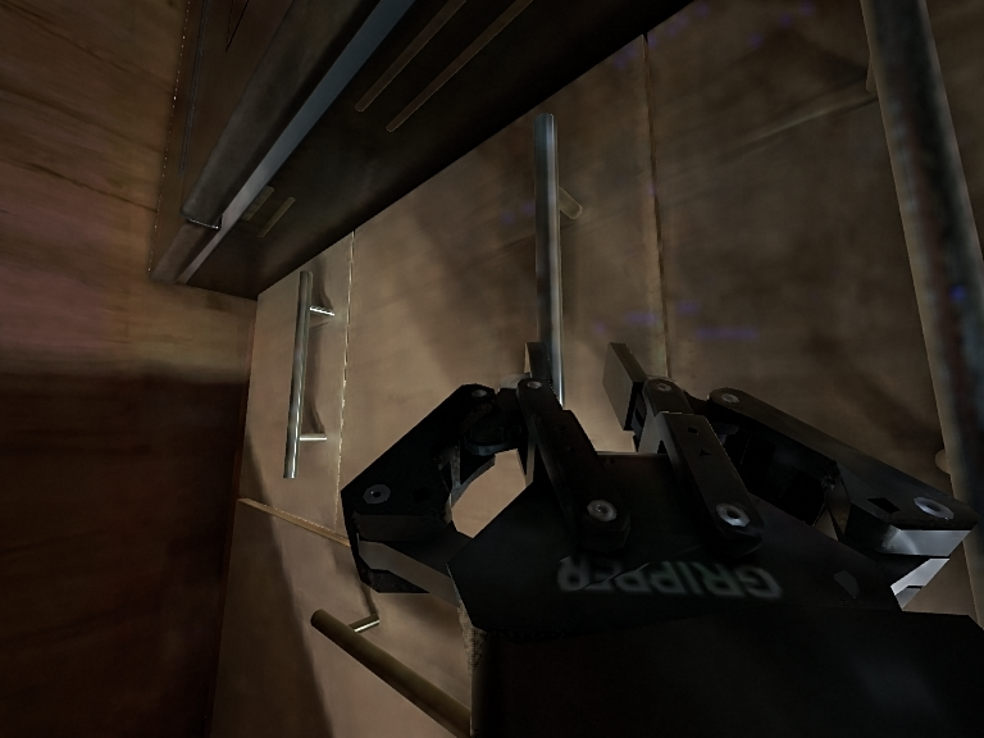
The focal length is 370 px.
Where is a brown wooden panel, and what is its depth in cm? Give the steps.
Position in the image: (306, 299)
Edges: (286, 513), (303, 263)
Size in pixels = √((303 - 286)² + (513 - 263)²) = 251 px
Real size ≈ 27.7 cm
Distance from the camera = focal length · real size / size in pixels = 370 · 27.7 / 251 = 40.8 cm
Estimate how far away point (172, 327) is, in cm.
57.9
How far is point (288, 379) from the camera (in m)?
0.46
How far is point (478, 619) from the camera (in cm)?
6.3
